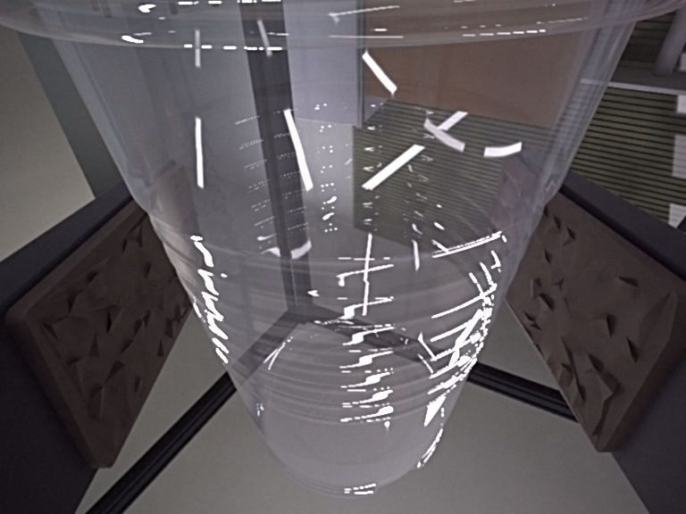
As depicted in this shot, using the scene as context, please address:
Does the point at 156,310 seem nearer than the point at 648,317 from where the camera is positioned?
No

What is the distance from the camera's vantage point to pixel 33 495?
0.039 m

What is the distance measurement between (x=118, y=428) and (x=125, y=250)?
0.90 inches

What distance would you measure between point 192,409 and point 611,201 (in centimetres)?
141.9

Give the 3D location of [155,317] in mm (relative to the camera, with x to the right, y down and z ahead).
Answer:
(-29, 9, 61)

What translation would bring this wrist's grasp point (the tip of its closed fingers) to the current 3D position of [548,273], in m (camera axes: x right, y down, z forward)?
(0.030, 0.010, -0.022)

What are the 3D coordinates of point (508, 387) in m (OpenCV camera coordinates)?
(0.561, 0.443, 1.341)

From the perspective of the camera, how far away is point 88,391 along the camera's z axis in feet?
0.148

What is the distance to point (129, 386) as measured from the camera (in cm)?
5.3

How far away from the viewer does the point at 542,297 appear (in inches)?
2.37

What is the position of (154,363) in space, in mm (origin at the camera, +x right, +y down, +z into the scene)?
(-29, 16, 60)

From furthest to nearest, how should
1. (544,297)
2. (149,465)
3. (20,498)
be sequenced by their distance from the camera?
1. (149,465)
2. (544,297)
3. (20,498)

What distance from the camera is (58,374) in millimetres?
41

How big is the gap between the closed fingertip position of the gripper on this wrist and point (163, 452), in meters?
1.376

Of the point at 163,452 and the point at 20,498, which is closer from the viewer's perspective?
the point at 20,498

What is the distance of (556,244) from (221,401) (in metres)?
1.452

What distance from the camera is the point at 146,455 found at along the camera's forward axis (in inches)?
45.78

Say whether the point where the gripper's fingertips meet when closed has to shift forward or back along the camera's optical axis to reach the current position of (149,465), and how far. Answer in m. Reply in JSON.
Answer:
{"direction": "forward", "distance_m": 1.064}

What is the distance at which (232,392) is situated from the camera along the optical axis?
4.576 feet

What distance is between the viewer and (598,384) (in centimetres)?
4.9

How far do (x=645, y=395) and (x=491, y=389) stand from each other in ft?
4.910

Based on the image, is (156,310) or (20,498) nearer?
(20,498)

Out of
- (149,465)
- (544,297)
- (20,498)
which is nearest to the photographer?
(20,498)

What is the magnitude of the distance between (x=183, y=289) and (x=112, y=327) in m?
0.023

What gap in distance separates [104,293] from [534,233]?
0.062 metres

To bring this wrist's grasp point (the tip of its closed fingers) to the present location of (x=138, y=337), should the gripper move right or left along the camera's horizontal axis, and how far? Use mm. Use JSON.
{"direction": "left", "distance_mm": 29}

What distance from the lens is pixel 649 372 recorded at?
40 millimetres
